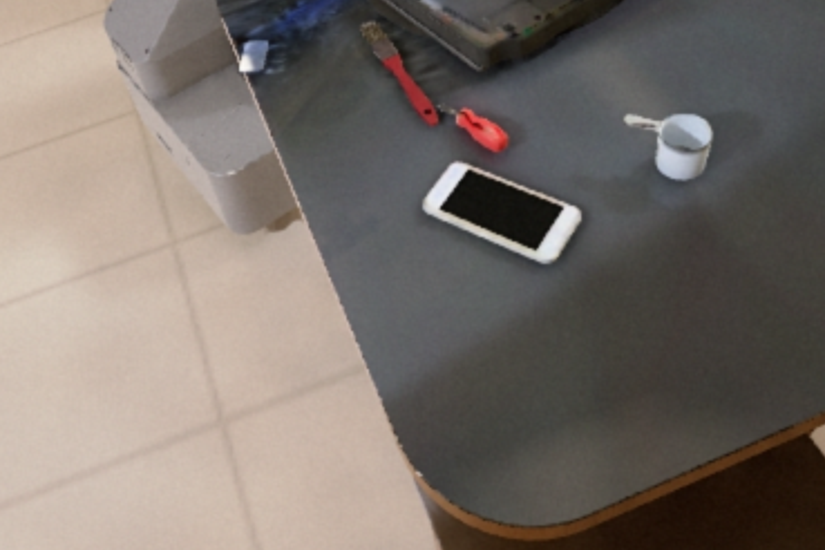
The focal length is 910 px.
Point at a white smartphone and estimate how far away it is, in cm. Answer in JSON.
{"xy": [475, 197], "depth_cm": 92.7}
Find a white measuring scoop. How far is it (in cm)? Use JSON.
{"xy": [689, 146], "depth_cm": 93.1}
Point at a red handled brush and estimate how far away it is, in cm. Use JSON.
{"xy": [416, 97], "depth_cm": 103.9}
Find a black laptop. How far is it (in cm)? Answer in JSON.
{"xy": [486, 1], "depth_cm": 107.8}
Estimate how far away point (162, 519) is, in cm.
157.7
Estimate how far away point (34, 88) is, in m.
2.403
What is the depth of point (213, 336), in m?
1.803
